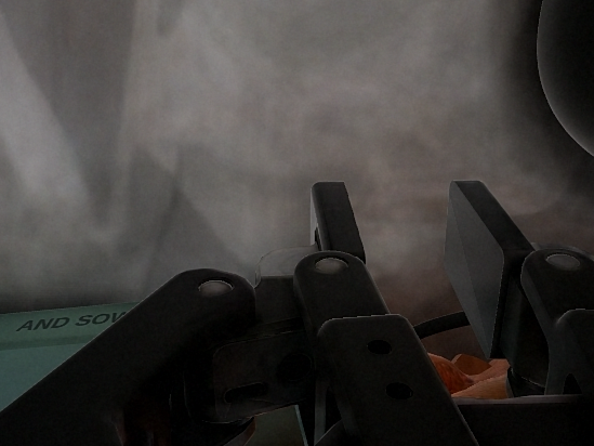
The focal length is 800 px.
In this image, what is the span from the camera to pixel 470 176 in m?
0.211

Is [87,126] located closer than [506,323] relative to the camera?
No

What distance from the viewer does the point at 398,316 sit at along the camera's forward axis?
0.105 meters

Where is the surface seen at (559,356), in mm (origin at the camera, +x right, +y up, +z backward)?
(35, -18, -108)

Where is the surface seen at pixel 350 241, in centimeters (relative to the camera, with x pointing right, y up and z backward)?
(0.9, -0.3, -14.0)

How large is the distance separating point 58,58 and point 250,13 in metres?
0.047

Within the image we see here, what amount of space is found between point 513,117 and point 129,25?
0.102m

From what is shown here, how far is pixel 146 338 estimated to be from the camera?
0.107 meters

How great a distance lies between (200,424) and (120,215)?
0.099m

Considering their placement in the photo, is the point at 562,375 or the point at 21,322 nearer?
the point at 562,375

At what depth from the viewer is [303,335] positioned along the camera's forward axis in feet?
0.402

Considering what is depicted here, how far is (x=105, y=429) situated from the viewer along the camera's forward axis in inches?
3.53

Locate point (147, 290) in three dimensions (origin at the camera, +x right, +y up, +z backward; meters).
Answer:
(-0.041, -0.019, -0.222)

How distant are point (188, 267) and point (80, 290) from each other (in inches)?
1.30

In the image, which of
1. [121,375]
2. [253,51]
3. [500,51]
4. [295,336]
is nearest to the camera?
[121,375]

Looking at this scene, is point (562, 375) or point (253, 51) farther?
point (253, 51)

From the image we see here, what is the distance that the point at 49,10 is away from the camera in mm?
183

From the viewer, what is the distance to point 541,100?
0.728ft

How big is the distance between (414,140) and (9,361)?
4.68 inches

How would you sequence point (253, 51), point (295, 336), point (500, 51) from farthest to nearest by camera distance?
point (500, 51) → point (253, 51) → point (295, 336)

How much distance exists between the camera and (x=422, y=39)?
0.194 m

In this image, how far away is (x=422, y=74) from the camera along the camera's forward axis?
19.6 centimetres

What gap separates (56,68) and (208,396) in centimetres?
10.2
